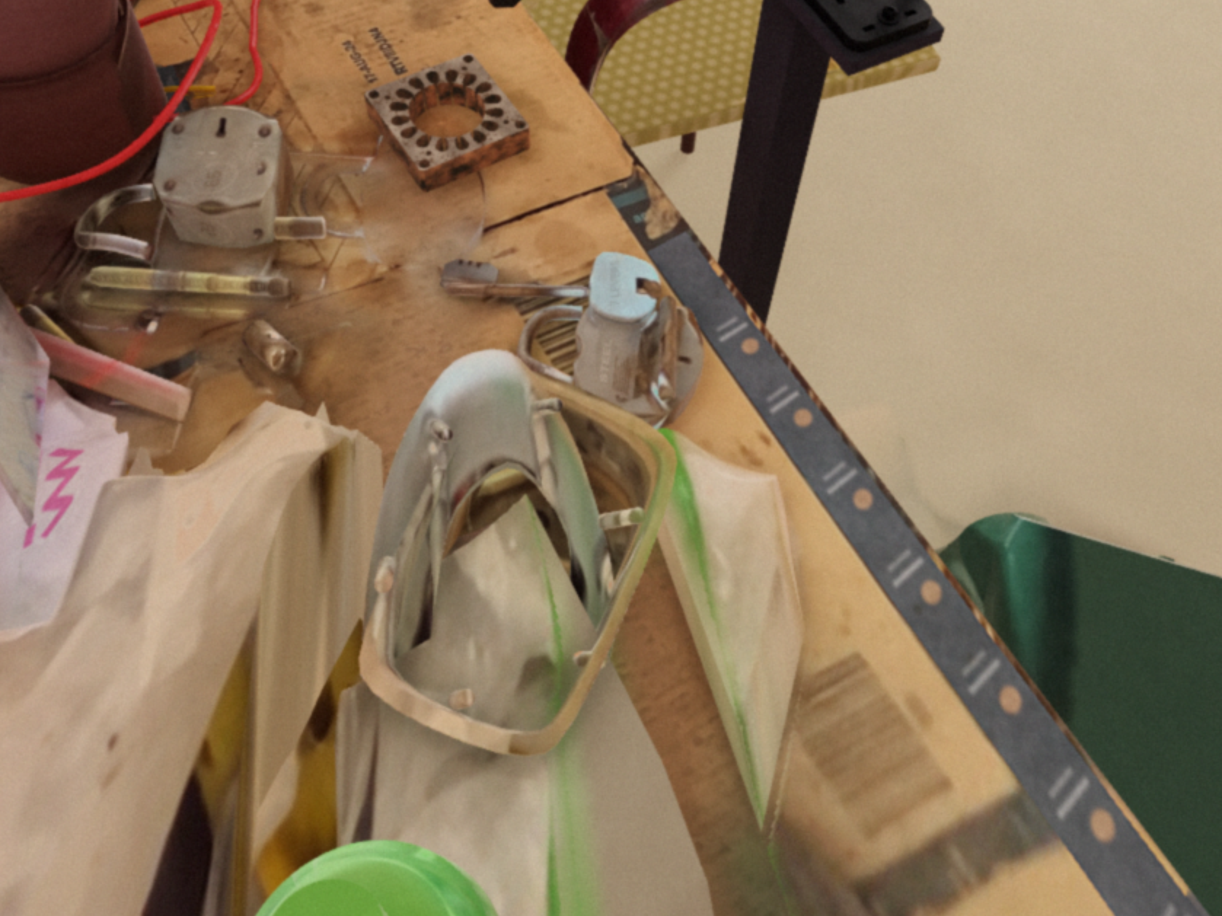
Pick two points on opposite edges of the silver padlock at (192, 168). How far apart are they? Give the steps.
True size: about 7.5 cm
Edges: (185, 112), (201, 242)
Size in the image = sqrt((201 - 185)^2 + (242 - 112)^2) = 131 px
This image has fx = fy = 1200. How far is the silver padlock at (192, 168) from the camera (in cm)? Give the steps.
Distance = focal length * true size / size in the image = 1200 * 7.5 / 131 = 68.7 cm
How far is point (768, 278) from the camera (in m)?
1.161
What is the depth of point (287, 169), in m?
0.687
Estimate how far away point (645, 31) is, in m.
1.223
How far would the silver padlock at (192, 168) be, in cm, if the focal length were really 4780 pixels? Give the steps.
Distance = focal length * true size / size in the image = 4780 * 7.5 / 131 = 273.7 cm
